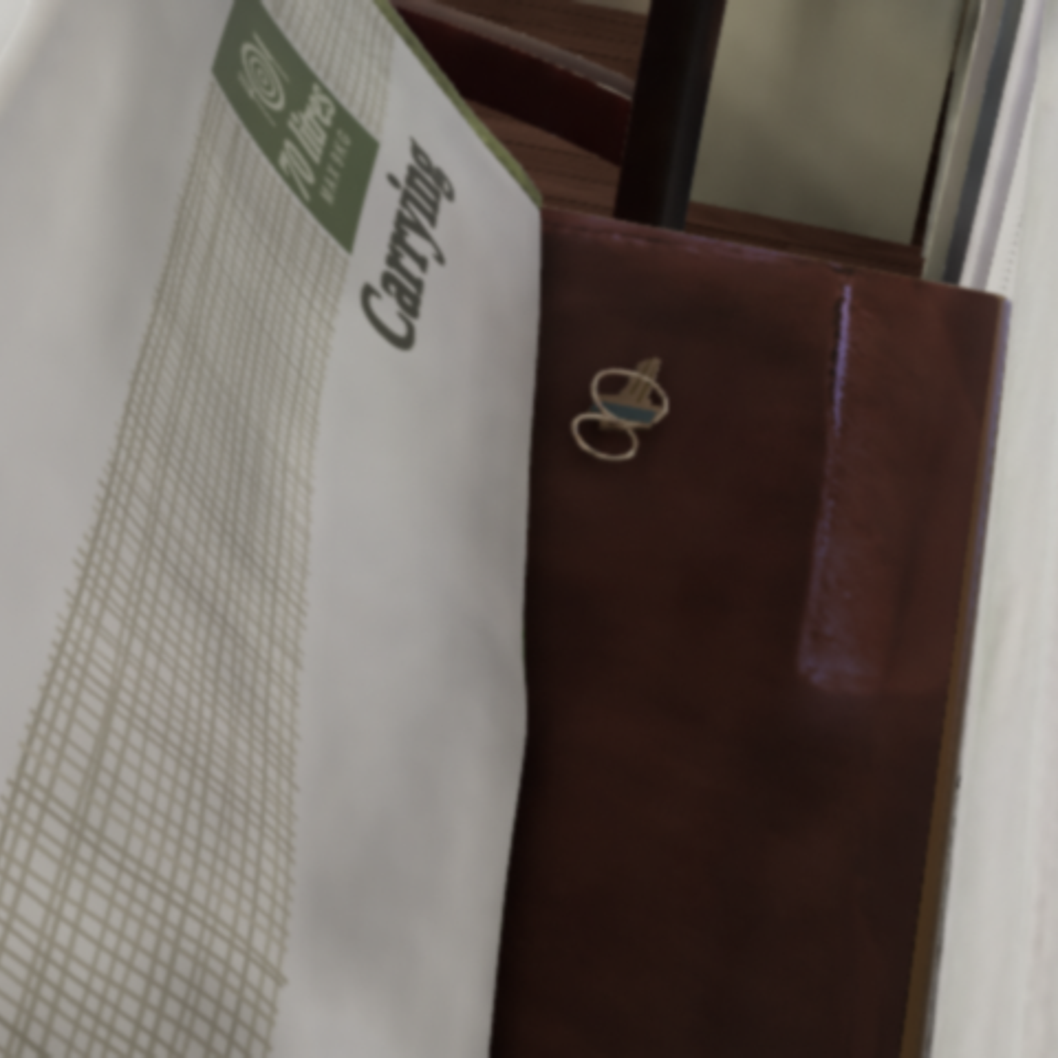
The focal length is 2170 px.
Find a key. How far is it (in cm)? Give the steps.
Pixel: (644, 415)
Opposite edges: (591, 389), (657, 423)
Size in the image = sqrt((657 - 591)**2 + (423 - 389)**2) = 74 px
Actual size ~ 2.5 cm
Depth = focal length * actual size / size in the image = 2170 * 2.5 / 74 = 73.3 cm
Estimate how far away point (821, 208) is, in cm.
246.9
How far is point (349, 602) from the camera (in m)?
0.537
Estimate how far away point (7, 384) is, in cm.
42.9
